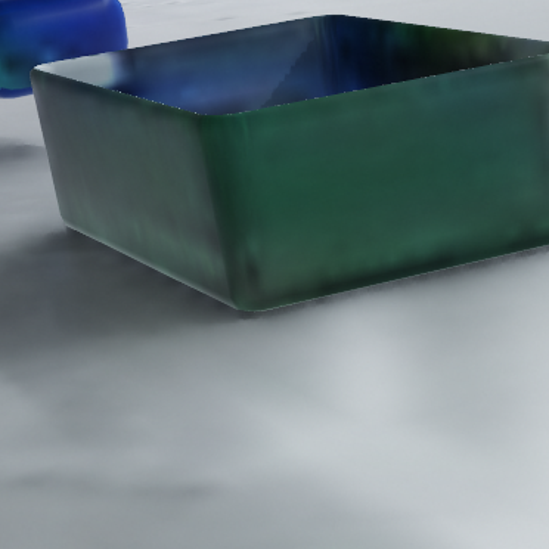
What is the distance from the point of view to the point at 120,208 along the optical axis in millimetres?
389

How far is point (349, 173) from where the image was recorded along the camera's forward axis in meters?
0.341

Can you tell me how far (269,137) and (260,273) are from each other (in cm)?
2.2

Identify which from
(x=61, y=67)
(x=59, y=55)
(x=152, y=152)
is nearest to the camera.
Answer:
(x=152, y=152)

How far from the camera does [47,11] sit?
1.698ft

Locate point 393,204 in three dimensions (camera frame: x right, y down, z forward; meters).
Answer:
(0.020, -0.012, 0.346)

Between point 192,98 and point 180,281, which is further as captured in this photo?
point 192,98

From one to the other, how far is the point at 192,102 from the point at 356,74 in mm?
35

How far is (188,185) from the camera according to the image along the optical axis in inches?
13.69

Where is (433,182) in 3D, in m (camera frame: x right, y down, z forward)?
(0.026, -0.015, 0.347)

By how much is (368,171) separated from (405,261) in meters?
0.017

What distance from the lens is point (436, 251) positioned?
0.351m

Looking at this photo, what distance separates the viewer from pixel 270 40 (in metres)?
0.446

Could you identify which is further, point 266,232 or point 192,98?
point 192,98

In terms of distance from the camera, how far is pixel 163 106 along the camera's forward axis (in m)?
0.351

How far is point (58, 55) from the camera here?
0.519 meters

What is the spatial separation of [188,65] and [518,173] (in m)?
0.108
